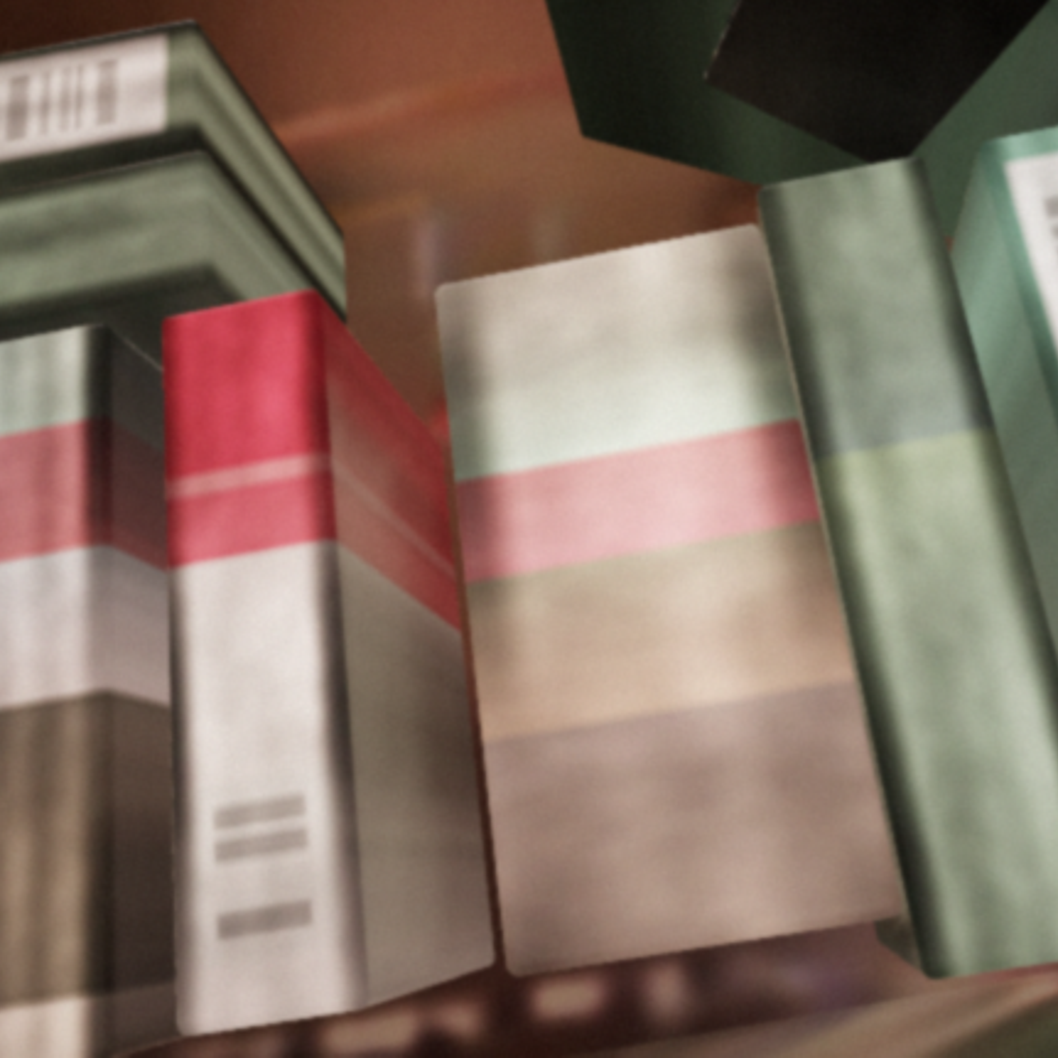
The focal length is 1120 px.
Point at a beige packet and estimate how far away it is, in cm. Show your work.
Location: (688, 806)
Edges: (597, 255), (705, 947)
Apparent size = √((705 − 597)² + (947 − 255)²) = 700 px
Physical size ≈ 7.8 cm
Depth = focal length × physical size ÷ apparent size = 1120 × 7.8 ÷ 700 = 12.5 cm
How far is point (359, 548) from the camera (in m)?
0.134
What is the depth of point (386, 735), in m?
0.131
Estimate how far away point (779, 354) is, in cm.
12.8
